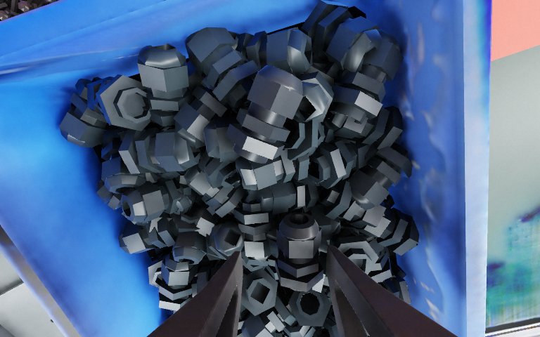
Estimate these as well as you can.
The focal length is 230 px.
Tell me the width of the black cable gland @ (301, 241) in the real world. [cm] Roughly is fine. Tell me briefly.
Around 2 centimeters, I'd say.

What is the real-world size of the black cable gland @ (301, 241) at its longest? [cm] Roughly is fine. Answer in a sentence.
It comes to about 3 centimeters.

